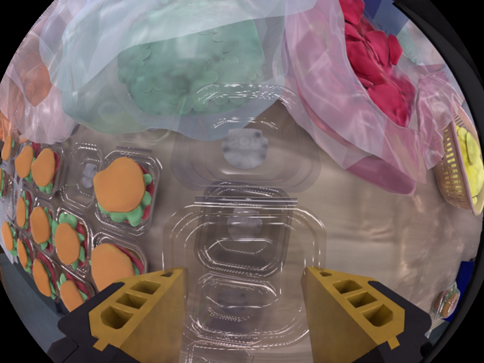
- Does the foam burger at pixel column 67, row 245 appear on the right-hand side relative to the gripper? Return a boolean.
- False
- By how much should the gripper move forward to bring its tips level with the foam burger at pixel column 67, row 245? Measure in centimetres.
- Roughly 3.1 cm ahead of the tips.
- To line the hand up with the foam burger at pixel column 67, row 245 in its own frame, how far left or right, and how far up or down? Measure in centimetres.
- It's 20.2 cm left and 3.6 cm down.
